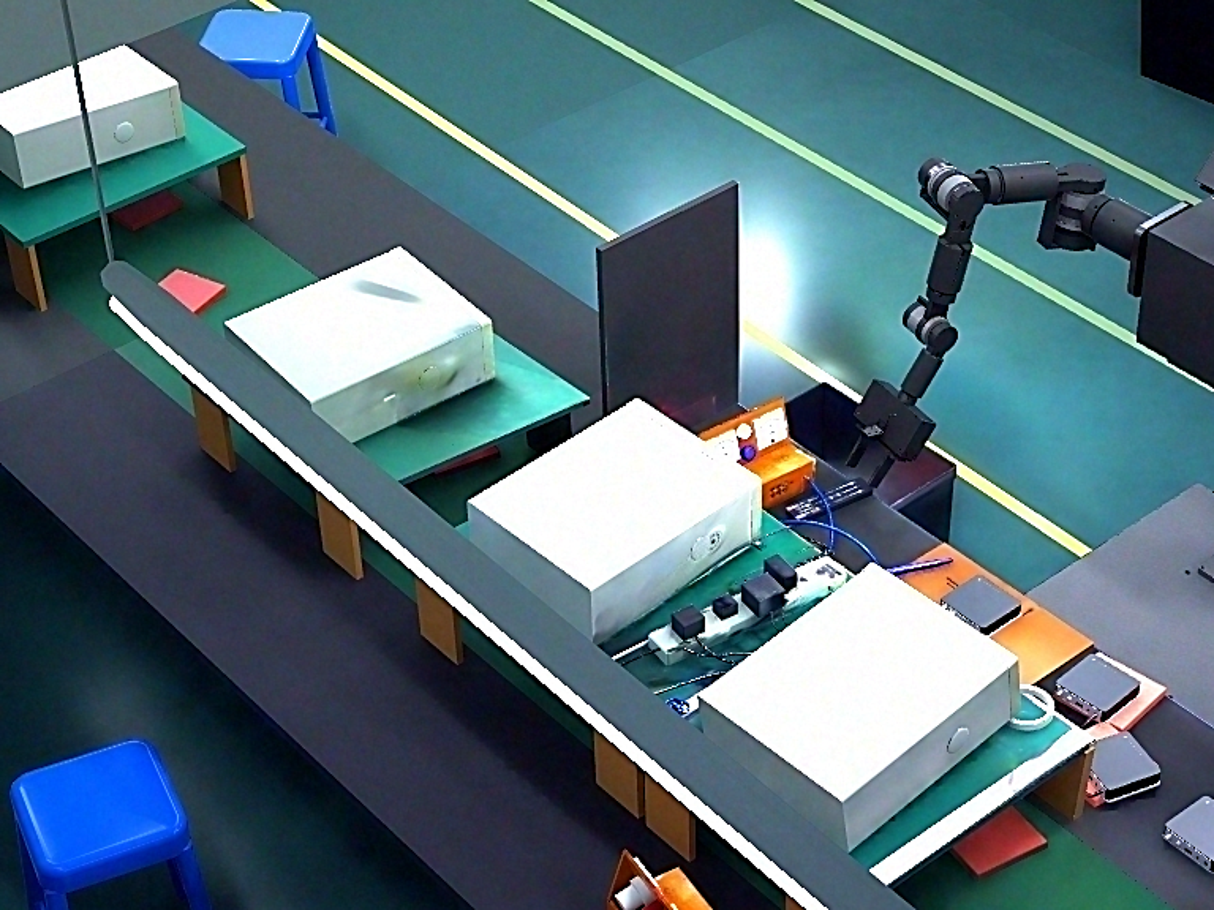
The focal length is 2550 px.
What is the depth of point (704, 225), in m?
4.809
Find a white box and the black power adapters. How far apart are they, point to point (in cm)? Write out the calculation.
White box: at (620, 542), depth ≈ 429.1 cm
Black power adapters: at (778, 582), depth ≈ 434.5 cm
Difference in the image plane ≈ 27.9 cm
Depth difference = 434.5 − 429.1 = 5.4 cm
Straight-line distance = √(difference in the image plane² + depth difference²) = √(27.9² + 5.4²) = 28.4 cm
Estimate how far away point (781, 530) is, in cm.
452.7
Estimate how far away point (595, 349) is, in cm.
529.5
